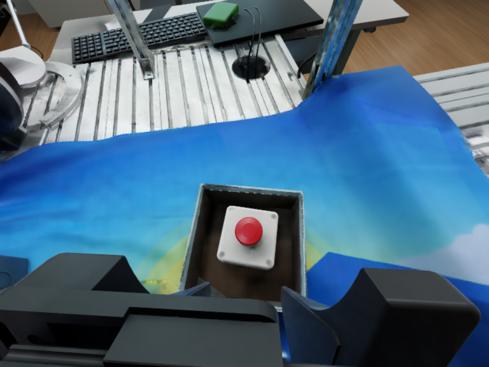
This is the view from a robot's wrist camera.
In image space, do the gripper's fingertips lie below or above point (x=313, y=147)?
below
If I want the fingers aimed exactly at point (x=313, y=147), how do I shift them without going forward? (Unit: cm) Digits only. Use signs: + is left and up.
[-12.3, +4.5]
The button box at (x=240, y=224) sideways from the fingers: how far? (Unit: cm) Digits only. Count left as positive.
+1.0
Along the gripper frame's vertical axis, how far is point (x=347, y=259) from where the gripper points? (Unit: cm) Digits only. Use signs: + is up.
-9.7
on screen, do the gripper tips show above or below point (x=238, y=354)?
above
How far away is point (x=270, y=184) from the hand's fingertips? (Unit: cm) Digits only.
23.4
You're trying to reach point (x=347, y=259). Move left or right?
right
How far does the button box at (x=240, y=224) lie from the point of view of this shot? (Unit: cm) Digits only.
23.3
